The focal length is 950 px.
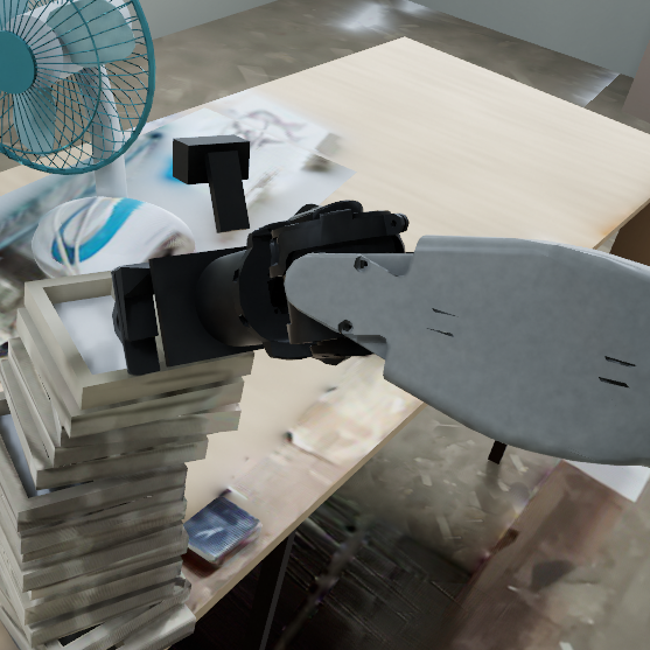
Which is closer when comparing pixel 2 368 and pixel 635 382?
pixel 635 382

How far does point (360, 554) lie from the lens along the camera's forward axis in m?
2.039

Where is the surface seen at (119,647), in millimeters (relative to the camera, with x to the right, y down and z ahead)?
(-158, 247, 729)

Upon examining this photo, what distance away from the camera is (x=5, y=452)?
64.9 cm

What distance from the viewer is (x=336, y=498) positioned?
2.159 metres

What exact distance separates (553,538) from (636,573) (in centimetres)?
19.0

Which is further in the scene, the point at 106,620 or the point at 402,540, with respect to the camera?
the point at 402,540

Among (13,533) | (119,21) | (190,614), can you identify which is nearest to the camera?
(13,533)

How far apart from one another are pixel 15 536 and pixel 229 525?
251 millimetres

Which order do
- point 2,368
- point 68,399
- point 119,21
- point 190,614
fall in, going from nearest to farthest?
point 68,399, point 2,368, point 190,614, point 119,21

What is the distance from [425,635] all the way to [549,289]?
1628 mm

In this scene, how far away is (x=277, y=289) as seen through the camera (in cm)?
59.8

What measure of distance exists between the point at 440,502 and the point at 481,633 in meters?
0.353

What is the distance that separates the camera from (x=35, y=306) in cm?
64.0

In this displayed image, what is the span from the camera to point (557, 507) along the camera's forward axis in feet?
7.508

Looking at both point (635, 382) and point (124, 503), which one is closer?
point (635, 382)

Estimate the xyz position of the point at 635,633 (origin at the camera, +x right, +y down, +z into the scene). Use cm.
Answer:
(64.5, 64.1, 202.3)

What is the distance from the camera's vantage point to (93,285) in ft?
2.214

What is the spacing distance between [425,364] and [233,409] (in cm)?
25.0

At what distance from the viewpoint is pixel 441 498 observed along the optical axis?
2.230 meters

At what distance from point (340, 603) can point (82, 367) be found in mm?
1444

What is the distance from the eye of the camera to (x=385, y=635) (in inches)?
74.20

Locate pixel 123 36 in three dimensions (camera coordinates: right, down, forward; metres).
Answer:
(-0.224, -0.320, 1.040)
